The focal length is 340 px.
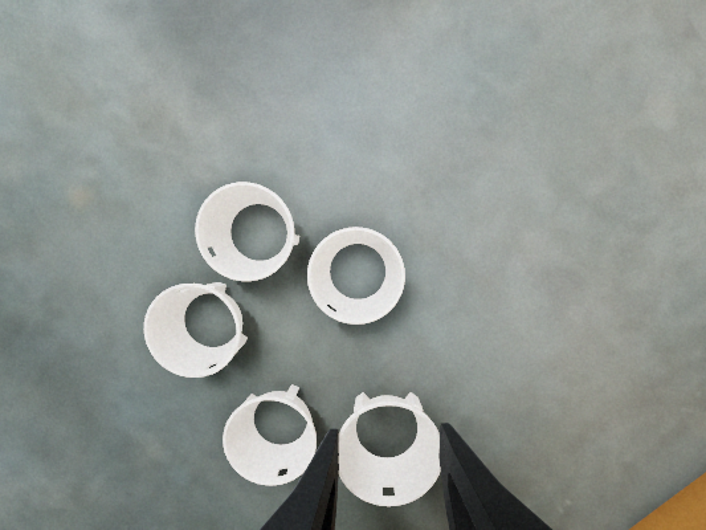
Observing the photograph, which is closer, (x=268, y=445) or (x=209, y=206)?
(x=209, y=206)

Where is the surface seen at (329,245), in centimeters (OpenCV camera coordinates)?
(-1.0, -0.8, 14.0)

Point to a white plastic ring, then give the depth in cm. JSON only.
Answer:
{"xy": [371, 471], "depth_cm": 13.2}

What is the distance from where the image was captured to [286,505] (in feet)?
0.267

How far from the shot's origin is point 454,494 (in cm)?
10.3

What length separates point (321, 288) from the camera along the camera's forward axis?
14.3 cm

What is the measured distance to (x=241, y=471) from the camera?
0.145 meters

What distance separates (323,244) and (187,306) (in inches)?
2.85

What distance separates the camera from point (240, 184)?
0.133 meters

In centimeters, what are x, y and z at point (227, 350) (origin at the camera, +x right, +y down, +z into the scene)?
(-5.5, 3.8, 15.2)

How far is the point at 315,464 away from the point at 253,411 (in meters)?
0.072

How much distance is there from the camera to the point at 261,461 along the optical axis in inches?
5.99

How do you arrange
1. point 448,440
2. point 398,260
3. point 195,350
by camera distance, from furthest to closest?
point 195,350
point 398,260
point 448,440

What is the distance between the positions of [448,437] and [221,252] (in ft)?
0.366

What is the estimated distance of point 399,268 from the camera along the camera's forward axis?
13.4cm

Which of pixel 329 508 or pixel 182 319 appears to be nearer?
pixel 329 508

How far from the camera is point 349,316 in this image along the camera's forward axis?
139mm

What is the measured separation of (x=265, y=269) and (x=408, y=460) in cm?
9.6
